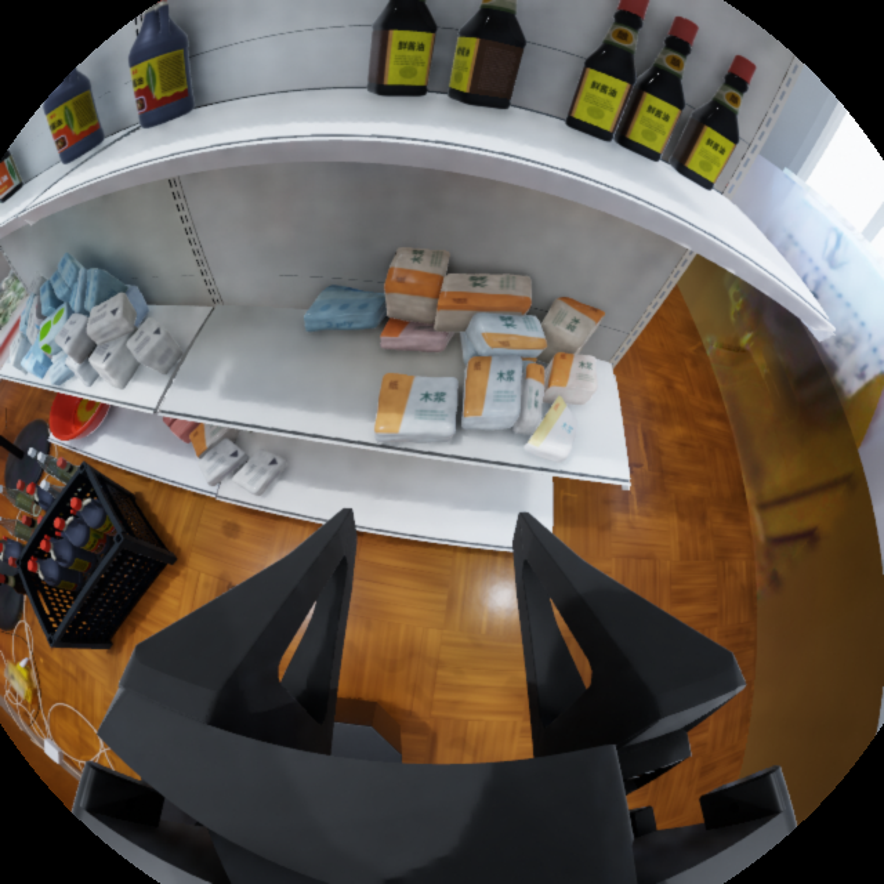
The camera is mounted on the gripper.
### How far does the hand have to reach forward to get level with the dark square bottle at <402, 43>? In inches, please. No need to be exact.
I'd say 12in.

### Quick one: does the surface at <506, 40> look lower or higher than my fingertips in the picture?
In the picture, the surface at <506, 40> appears higher than the fingertips.

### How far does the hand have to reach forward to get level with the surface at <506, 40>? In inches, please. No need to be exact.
I'd say 12in.

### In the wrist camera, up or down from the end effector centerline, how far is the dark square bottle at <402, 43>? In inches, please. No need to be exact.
Just 13in up.

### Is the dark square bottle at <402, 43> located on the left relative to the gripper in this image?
Yes

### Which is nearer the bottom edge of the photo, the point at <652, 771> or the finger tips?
The point at <652, 771> is closer to the bottom edge than the finger tips.

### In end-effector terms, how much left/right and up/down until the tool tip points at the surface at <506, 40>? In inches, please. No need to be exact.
Shift it 3in to the right and 13in up.

